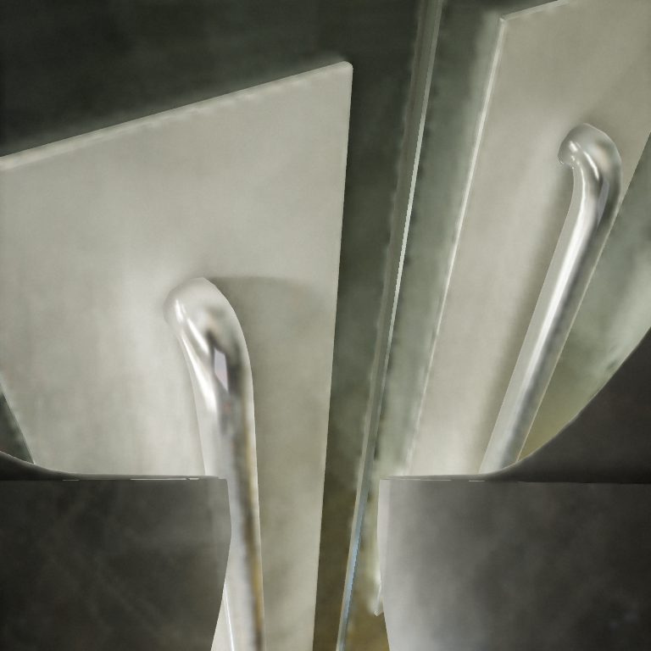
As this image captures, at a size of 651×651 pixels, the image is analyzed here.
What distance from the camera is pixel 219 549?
0.330 ft

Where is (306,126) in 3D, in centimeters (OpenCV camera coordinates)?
(-0.3, -2.7, 9.9)

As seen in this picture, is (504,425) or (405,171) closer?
(405,171)

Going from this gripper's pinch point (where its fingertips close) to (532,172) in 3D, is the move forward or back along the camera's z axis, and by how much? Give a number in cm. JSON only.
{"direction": "forward", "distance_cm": 2.9}

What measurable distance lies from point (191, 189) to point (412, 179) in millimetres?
46

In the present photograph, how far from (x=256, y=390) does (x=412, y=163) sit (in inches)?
1.92

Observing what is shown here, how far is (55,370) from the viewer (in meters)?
0.10

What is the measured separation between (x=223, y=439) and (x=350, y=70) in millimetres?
57

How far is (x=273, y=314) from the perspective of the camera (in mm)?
120

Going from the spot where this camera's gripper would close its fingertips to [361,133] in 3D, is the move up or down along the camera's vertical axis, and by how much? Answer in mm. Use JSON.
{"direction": "up", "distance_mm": 57}

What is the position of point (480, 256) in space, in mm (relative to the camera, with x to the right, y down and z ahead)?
(32, -14, 148)

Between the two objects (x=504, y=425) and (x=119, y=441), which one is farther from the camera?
(x=504, y=425)

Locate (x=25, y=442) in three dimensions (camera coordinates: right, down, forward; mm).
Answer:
(-44, 17, 106)

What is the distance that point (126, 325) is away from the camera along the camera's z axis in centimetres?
10.2

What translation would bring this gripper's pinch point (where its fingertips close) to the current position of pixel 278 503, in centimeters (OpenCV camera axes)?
(-0.7, 1.3, 5.1)

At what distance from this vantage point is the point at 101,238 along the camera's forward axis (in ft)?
0.30

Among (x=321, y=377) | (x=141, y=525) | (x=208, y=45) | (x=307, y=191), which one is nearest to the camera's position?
(x=141, y=525)

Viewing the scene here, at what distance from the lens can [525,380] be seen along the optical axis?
17.7 cm

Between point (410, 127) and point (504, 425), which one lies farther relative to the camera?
point (504, 425)

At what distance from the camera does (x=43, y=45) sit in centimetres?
7.4

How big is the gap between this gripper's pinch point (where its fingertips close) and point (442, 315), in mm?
60

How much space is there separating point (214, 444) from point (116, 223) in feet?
0.13

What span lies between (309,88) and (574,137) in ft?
0.22

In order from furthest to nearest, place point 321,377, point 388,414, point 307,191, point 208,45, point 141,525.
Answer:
point 388,414 → point 321,377 → point 307,191 → point 208,45 → point 141,525

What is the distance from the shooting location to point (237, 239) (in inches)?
4.10

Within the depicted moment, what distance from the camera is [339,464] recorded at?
6.83 inches

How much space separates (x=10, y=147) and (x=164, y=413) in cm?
5.3
